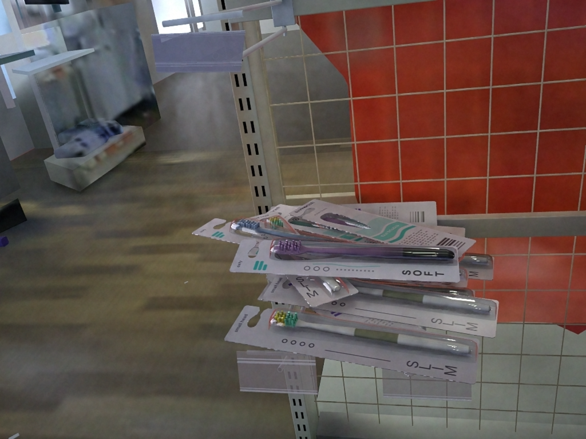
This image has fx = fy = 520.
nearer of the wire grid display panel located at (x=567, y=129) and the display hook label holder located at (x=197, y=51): display hook label holder
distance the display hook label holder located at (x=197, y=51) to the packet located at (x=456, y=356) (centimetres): 32.3
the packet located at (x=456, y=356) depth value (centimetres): 43.9
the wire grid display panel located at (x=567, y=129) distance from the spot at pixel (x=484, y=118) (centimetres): 10.7
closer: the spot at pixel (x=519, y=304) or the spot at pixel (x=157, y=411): spot at pixel (x=519, y=304)
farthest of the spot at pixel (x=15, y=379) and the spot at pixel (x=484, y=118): spot at pixel (x=15, y=379)
